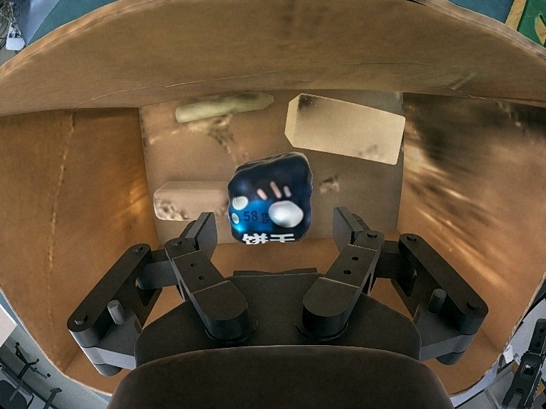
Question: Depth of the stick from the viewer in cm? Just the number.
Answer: 16.5

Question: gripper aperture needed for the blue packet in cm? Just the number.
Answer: 5.4

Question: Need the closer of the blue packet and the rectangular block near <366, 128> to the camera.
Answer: rectangular block

